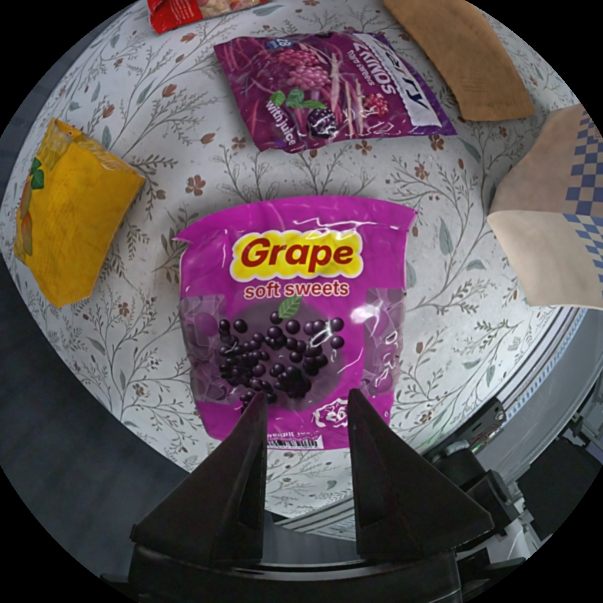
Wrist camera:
What is the depth value of the point at (x=219, y=412) (mm)?
It's 133 mm away.
What is the depth value of the purple snack bag at (x=309, y=100) (mm)?
It's 111 mm away.
What is the depth value of the yellow mango snack bag at (x=73, y=234) (mm)?
It's 104 mm away.
What is the depth value of the point at (x=261, y=269) (mm)?
It's 118 mm away.
What is the depth value of the point at (x=89, y=310) (mm)?
It's 174 mm away.
What is the depth value of the point at (x=303, y=377) (mm)?
It's 125 mm away.
